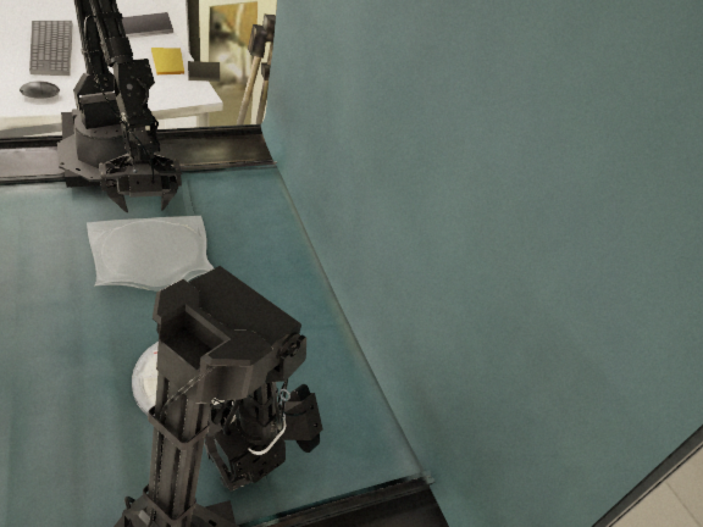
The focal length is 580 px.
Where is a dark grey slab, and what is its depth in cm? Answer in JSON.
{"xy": [160, 23], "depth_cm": 195.5}
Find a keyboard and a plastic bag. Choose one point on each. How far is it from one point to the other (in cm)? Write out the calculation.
Keyboard: at (51, 39), depth ≈ 175.0 cm
Plastic bag: at (158, 265), depth ≈ 109.9 cm
Offset in the image plane ≈ 85.4 cm
Depth offset = 175.0 - 109.9 = 65.1 cm
Total distance = sqrt(offset in the image plane^2 + depth offset^2) = sqrt(85.4^2 + 65.1^2) = 107.4 cm
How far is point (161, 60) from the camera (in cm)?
177.1
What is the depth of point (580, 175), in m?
0.546
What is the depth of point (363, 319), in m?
1.059
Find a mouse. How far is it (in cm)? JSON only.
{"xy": [36, 90], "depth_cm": 149.5}
